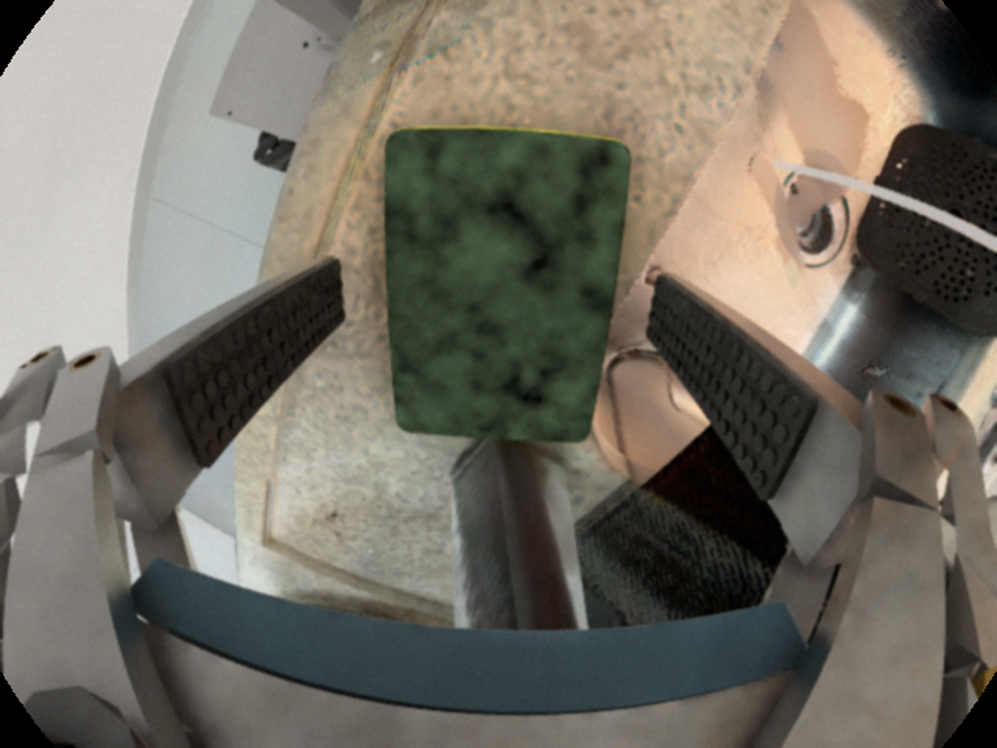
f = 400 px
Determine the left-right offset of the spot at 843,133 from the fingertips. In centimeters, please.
30.6cm right
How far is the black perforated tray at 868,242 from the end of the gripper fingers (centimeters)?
36.7cm
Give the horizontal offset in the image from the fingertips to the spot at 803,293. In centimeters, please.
27.8cm right
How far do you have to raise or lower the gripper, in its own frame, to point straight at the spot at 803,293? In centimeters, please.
3.6cm down
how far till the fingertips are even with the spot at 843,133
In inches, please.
6.6in
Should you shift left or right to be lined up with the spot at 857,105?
Right
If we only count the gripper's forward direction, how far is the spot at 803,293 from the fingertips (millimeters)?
168mm
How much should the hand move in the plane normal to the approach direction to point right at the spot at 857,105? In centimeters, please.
32.5cm right, then 15.9cm up
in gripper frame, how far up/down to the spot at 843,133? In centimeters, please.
12.4cm up
